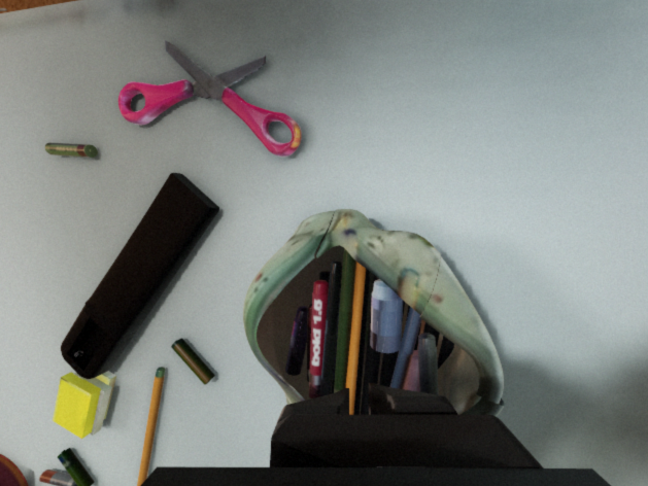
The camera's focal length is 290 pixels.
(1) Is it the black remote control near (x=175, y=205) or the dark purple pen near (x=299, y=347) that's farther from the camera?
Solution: The black remote control.
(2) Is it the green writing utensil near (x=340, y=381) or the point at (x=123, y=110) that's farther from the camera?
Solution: The point at (x=123, y=110).
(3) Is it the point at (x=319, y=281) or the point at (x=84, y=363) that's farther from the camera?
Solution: The point at (x=84, y=363).
